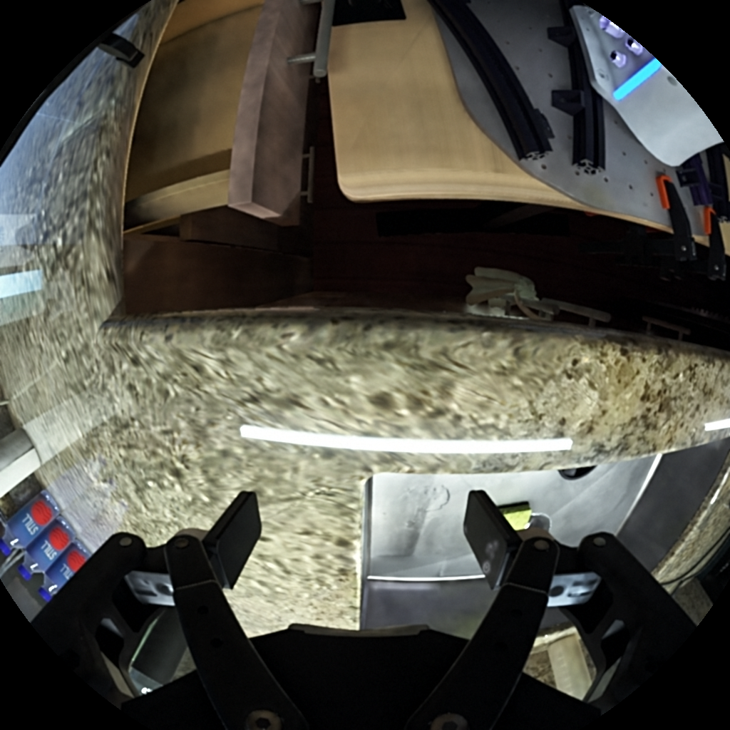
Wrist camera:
> How far into the scene is the point at (558, 212), counting from the camera? (in cm) Return JSON.
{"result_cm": 81.1}
> Depth reading at the point at (80, 532)? (in cm) Return JSON.
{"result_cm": 30.2}
> If you measured straight from the point at (80, 532) to the point at (644, 247) with a ruler, what would you get? (in cm) Return JSON.
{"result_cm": 104.0}
> How far does the camera sit from the point at (234, 100)? (in cm) Return JSON.
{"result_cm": 20.6}
> closer to camera: the point at (161, 117) or the point at (410, 399)? Return JSON.
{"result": "point at (410, 399)"}
> From where this photo was taken, how far away is the point at (346, 558)? (in cm) Return JSON.
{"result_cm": 19.9}
